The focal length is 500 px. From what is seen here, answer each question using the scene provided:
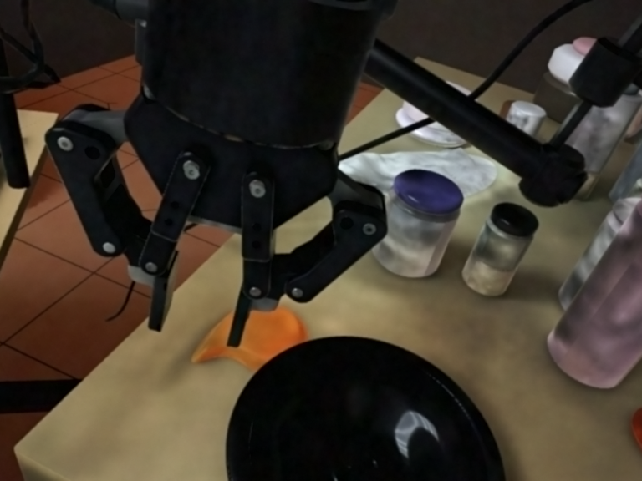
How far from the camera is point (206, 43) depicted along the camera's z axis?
0.470 feet

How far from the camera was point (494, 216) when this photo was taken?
514 millimetres

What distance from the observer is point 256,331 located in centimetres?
43.9

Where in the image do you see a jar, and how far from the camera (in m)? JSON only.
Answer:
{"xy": [513, 243], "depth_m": 0.507}

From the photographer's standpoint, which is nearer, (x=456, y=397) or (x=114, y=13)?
(x=456, y=397)

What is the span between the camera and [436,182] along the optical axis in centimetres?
53.2

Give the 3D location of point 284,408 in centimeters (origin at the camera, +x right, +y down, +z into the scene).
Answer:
(-2.7, 12.4, 37.0)

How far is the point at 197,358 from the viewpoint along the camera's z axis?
1.371 ft

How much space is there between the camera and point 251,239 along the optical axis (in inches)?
8.10

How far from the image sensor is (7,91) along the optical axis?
0.30 m

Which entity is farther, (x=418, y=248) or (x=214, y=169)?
(x=418, y=248)

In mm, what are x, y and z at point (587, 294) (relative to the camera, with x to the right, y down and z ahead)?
(243, 49, 451)

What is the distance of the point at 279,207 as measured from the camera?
0.20m

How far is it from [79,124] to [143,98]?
3.0 centimetres

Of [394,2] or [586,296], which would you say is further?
[586,296]

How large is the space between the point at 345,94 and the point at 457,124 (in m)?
0.16

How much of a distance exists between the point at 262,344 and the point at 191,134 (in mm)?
275

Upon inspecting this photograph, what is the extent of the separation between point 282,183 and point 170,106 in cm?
5.2
